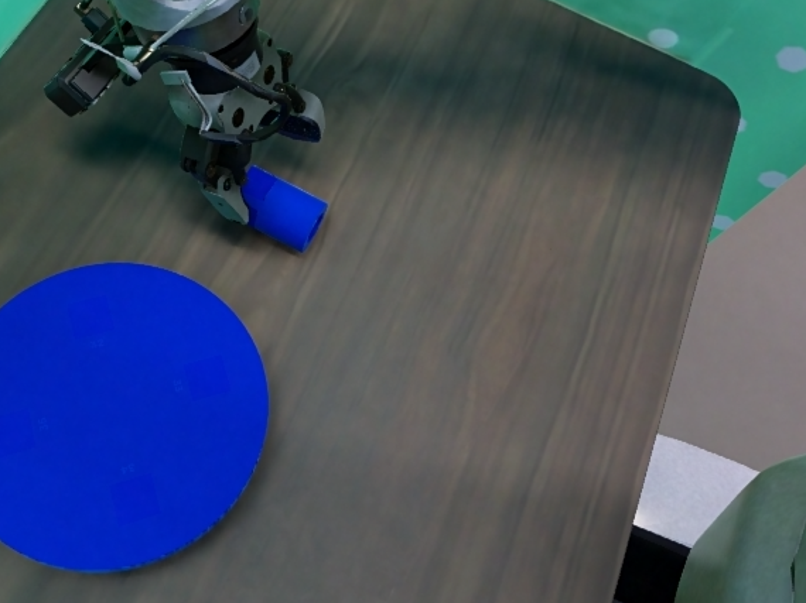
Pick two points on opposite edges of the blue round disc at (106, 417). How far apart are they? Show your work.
True span ≈ 20.2 cm
Edges: (106, 263), (106, 573)
Span in the image = 573 - 263 = 310 px
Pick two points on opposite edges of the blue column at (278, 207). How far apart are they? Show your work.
True span ≈ 4.3 cm
Edges: (265, 234), (291, 183)
Span in the image = √((291 - 265)² + (234 - 183)²) = 57 px
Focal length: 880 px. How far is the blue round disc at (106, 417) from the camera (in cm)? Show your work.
Distance = focal length × true span / span in the image = 880 × 20.2 / 310 = 57.3 cm
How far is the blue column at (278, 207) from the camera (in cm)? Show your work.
Distance = focal length × true span / span in the image = 880 × 4.3 / 57 = 66.4 cm
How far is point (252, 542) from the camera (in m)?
0.591
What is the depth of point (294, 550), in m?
0.594
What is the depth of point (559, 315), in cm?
70.4
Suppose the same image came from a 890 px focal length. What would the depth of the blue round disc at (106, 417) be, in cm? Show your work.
Distance = focal length × true span / span in the image = 890 × 20.2 / 310 = 58.0 cm
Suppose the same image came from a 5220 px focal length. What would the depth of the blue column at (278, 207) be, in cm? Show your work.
Distance = focal length × true span / span in the image = 5220 × 4.3 / 57 = 393.8 cm
